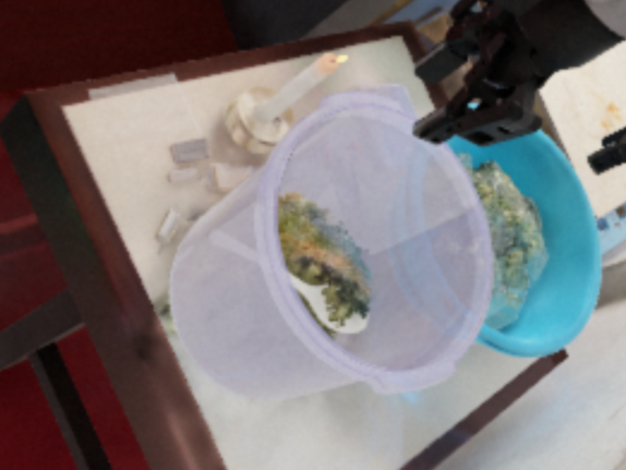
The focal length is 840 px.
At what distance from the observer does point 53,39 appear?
0.925 metres

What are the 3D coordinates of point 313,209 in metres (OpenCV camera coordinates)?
(0.002, -0.022, 0.735)

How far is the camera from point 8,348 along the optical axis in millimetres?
957

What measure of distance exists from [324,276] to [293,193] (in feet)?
0.251

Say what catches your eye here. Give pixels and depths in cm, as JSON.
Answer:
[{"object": "lavender plastic bucket", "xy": [413, 195], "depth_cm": 68.2}, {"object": "candle holder", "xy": [260, 118], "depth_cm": 73.8}]

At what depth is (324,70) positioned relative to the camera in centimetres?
65.2

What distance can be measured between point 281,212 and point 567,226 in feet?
1.043

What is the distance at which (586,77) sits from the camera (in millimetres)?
1304

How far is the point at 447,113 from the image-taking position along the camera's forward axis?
544 mm

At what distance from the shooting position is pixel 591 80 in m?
1.310

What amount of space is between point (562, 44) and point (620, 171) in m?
0.888

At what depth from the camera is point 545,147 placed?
0.837 metres

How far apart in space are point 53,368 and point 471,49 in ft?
1.868

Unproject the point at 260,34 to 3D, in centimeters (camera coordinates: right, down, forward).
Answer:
(-6.6, -26.3, 111.4)

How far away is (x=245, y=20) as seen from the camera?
3.686ft
